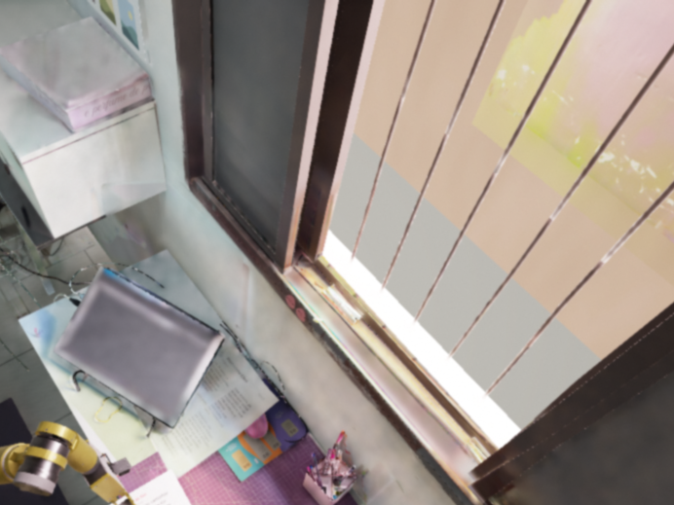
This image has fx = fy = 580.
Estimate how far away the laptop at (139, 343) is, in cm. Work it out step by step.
Physical span ≈ 25.2 cm
Edge pixels: (112, 390), (165, 299)
Span in pixels = √((165 - 112)² + (390 - 299)²) = 105 px
Depth = focal length · physical span / span in pixels = 580 · 25.2 / 105 = 139.2 cm
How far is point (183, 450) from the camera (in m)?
1.370
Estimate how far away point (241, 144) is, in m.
1.081
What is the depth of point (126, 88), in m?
1.169
